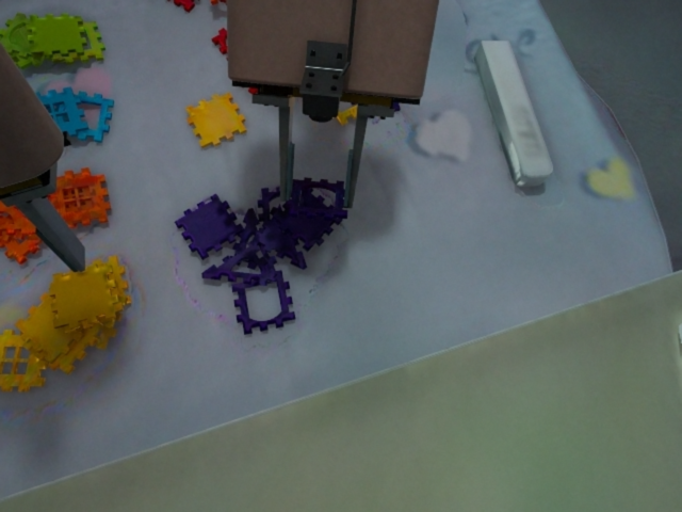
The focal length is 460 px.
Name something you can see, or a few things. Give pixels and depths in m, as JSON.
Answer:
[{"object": "purple toy tile", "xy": [250, 214], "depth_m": 0.431}, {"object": "yellow toy tile", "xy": [88, 337], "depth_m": 0.388}, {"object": "lime square", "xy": [68, 31], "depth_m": 0.465}, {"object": "purple triangle", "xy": [276, 237], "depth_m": 0.422}, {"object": "white bar", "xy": [513, 124], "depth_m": 0.448}]

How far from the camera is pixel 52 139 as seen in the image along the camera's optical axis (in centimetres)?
24.1

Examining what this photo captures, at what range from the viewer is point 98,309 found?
384mm

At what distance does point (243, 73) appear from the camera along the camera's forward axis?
1.061 ft

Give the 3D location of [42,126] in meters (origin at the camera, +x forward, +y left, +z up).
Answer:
(0.233, 0.151, 0.066)

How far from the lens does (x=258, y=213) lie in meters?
0.432

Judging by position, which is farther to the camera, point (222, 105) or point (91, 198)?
point (222, 105)

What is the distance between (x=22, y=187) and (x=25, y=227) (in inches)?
7.65

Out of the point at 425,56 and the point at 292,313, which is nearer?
the point at 425,56

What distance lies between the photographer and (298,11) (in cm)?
30.7

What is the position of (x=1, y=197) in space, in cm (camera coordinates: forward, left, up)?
(24.6, 18.1, 3.1)

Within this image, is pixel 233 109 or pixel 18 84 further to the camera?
pixel 233 109

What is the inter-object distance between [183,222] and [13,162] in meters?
0.199

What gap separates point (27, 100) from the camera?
22.4 centimetres

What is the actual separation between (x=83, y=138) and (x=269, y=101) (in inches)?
8.78

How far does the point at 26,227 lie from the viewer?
16.00 inches

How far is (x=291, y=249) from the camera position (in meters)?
0.420

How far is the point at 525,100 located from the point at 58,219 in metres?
0.420
